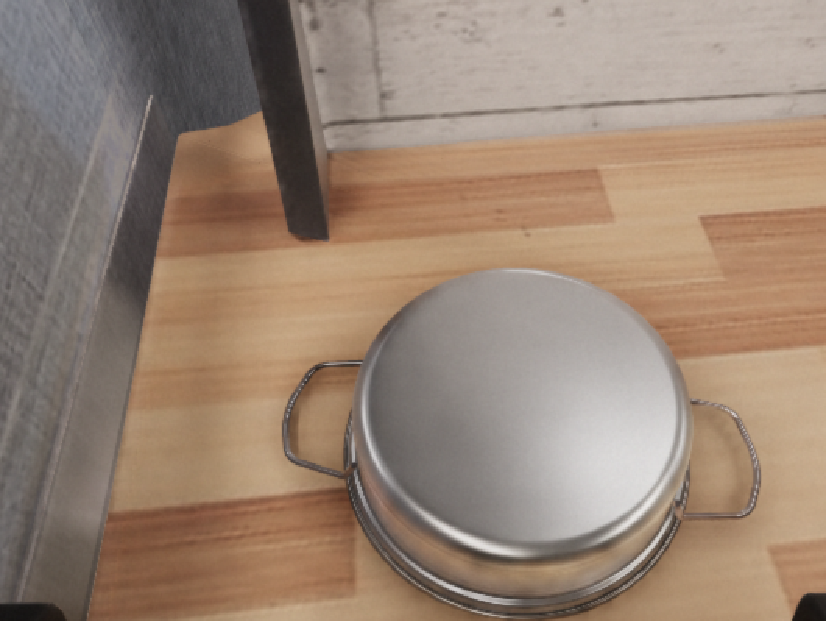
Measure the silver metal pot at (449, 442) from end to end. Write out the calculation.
Physical size ≈ 9.4 cm
Edge pixels: (395, 312), (644, 577)
Apparent size = √((644 − 395)² + (577 − 312)²) = 364 px
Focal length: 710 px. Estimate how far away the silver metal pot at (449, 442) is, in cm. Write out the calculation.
Depth = focal length × physical size / apparent size = 710 × 9.4 / 364 = 18.3 cm
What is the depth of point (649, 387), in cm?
18.1
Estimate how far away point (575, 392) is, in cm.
18.0
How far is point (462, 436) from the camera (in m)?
0.172
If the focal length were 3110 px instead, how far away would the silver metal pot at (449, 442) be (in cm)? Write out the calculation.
Depth = focal length × physical size / apparent size = 3110 × 9.4 / 364 = 80.3 cm
